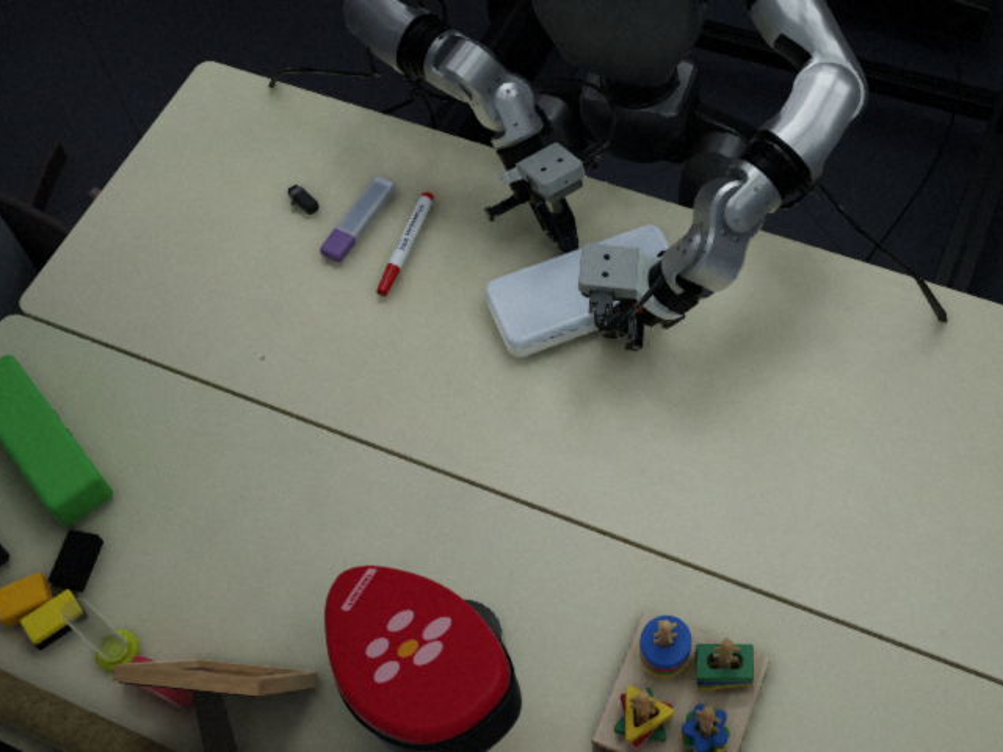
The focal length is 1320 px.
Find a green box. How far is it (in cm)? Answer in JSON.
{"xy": [55, 462], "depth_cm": 126.8}
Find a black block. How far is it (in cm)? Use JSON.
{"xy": [76, 564], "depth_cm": 124.3}
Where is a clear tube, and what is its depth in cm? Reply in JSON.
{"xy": [124, 646], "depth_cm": 120.1}
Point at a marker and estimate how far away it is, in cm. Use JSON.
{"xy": [381, 187], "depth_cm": 146.4}
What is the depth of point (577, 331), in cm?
135.7
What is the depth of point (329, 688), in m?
1.190
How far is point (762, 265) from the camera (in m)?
1.406
